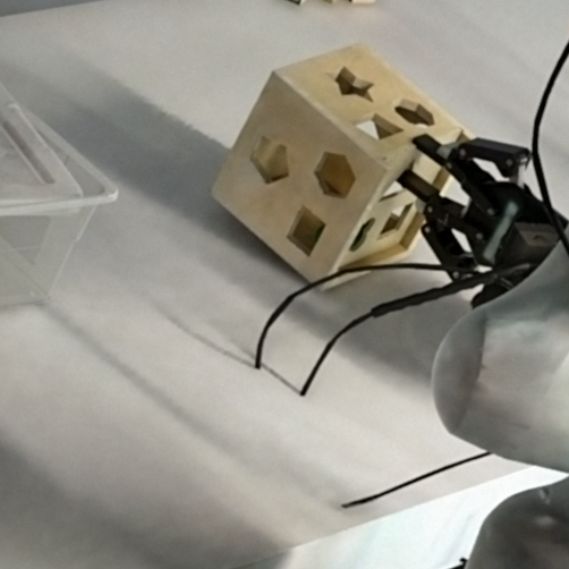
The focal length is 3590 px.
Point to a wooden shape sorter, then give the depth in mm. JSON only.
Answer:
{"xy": [324, 160], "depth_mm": 3118}

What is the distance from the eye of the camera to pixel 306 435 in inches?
115.02

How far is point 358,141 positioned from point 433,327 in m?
0.185

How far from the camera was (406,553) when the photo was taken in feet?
9.543

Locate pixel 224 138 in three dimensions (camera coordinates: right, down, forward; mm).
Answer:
(-55, -136, 3349)

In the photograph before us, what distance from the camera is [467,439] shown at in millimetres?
2529

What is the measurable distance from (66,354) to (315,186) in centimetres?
31.8

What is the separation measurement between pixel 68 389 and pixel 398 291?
424 mm

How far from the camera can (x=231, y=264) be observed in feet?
10.296

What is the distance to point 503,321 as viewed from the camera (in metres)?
2.510

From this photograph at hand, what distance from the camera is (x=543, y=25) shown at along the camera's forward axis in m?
3.810

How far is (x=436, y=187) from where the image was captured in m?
3.205

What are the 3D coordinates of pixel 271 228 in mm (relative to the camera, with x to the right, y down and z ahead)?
(-11, -49, 3157)

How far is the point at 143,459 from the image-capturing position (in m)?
2.815

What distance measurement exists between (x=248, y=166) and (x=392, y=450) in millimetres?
343
